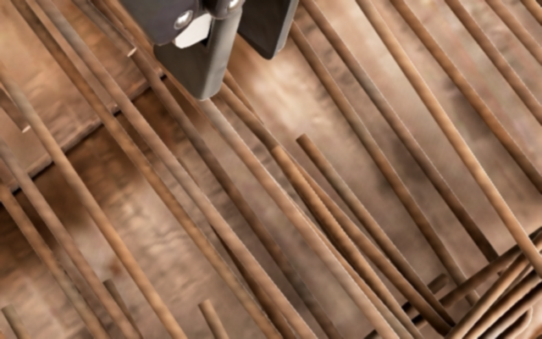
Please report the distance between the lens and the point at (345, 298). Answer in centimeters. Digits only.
39.3
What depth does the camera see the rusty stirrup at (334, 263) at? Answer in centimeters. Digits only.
35.4
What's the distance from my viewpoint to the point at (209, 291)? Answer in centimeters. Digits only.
39.1
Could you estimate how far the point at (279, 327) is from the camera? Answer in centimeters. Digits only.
36.8
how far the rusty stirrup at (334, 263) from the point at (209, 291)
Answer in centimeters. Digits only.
5.3
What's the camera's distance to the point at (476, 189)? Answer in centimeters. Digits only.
40.2
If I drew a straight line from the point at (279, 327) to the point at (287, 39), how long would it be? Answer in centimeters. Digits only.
9.7
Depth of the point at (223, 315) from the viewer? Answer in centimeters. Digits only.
39.0
